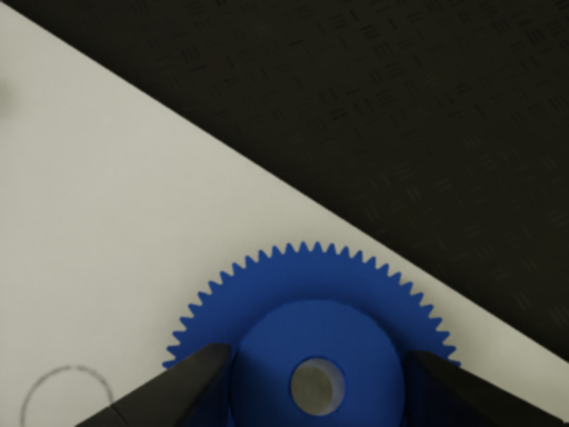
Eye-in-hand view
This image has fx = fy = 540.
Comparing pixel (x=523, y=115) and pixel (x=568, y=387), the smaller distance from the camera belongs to pixel (x=568, y=387).
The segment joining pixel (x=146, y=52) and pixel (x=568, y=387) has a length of 16.3 centimetres.
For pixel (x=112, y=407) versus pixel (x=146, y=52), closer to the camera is pixel (x=112, y=407).
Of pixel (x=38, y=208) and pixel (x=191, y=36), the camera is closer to pixel (x=38, y=208).
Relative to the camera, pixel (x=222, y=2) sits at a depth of 19.1 centimetres.
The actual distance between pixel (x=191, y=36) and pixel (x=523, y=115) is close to 11.5 centimetres.
